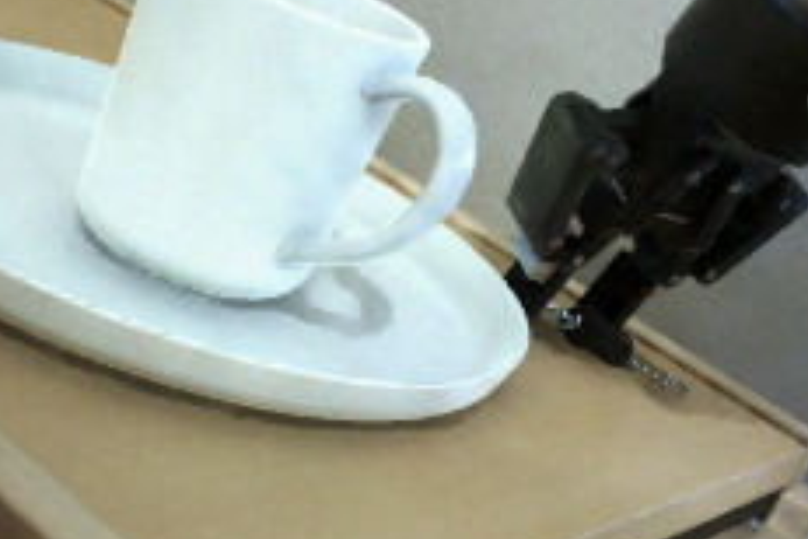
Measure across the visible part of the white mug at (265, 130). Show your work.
Physical span ≈ 11.5 cm
Edge pixels: (112, 82), (461, 192)
Apparent span = sqrt((461 - 112)^2 + (192 - 82)^2) = 366 px
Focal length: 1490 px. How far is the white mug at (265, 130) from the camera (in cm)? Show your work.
Distance from the camera = focal length * physical span / apparent span = 1490 * 11.5 / 366 = 46.8 cm
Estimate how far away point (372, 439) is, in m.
0.447
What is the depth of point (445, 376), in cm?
50.1
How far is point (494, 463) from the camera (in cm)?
46.9
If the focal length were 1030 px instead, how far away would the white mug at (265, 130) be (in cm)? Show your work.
Distance from the camera = focal length * physical span / apparent span = 1030 * 11.5 / 366 = 32.4 cm
